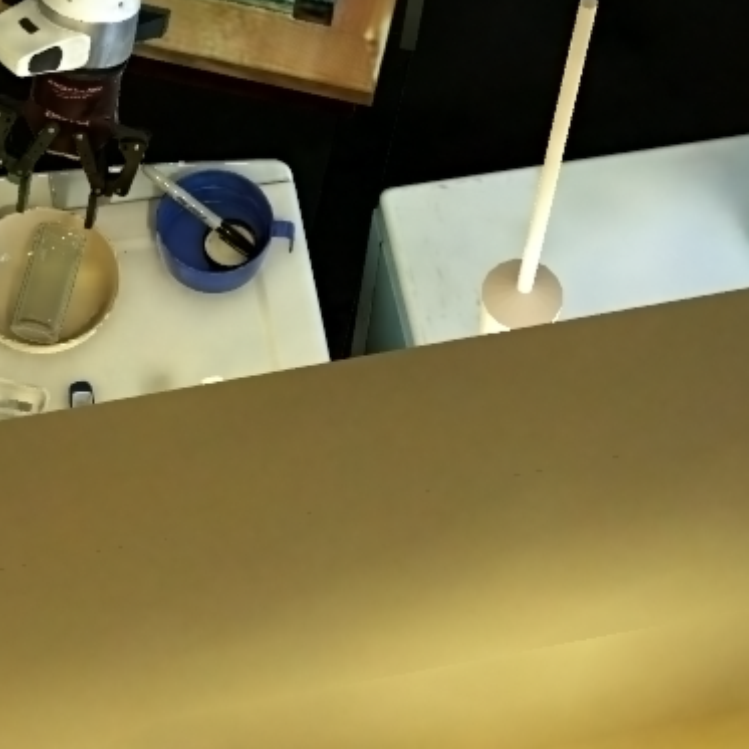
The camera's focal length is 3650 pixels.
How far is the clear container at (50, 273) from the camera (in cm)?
326.1
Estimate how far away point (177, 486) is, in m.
1.673
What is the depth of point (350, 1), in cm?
366.6
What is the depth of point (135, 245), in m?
3.318
